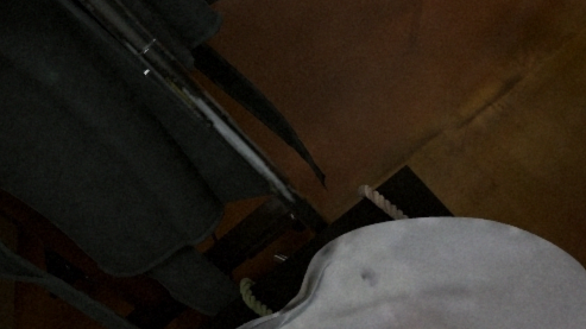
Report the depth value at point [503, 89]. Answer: Somewhere near 150.9 cm.
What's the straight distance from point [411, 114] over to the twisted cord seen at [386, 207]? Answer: That's roughly 84.1 cm.
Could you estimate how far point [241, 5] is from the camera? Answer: Point [241, 5] sits about 239.8 cm away.
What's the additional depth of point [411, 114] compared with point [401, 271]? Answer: 91.6 cm more distance.
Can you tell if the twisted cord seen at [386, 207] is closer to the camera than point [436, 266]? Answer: No.
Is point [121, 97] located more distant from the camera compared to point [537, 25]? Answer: No.
